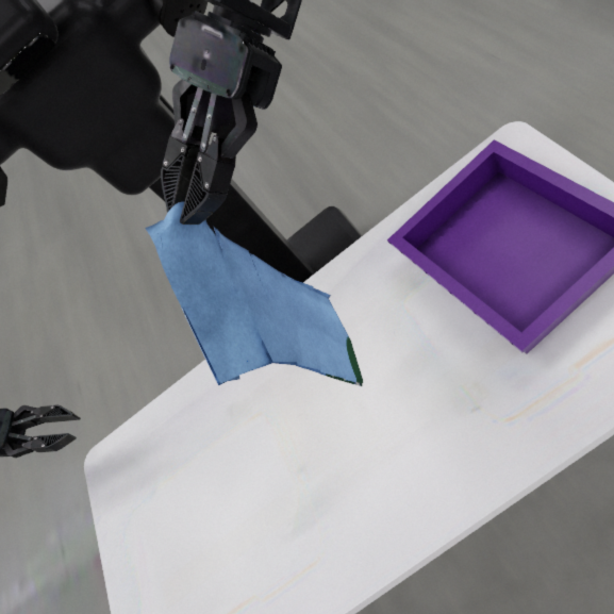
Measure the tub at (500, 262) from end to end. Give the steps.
Physical span ≈ 28.0 cm
Edge pixels: (463, 305), (568, 178)
Apparent span = √((568 - 463)² + (305 - 178)²) = 165 px
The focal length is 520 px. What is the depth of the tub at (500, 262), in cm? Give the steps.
Distance from the camera = focal length × physical span / apparent span = 520 × 28.0 / 165 = 88.2 cm
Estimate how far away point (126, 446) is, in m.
1.135
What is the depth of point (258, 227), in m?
1.440
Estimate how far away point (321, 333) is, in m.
0.743
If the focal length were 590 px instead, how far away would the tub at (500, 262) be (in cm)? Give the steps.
Distance from the camera = focal length × physical span / apparent span = 590 × 28.0 / 165 = 100.1 cm
